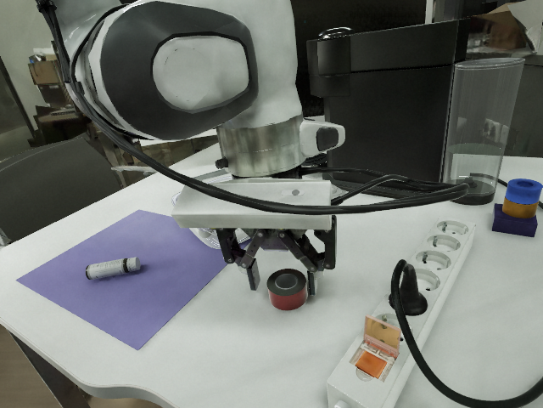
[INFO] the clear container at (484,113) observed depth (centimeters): 48.9
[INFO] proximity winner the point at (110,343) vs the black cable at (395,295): black cable at (395,295)
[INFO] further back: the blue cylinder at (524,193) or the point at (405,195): point at (405,195)
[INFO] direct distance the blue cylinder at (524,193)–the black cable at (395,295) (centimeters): 32.6
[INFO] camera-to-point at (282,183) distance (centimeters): 26.5
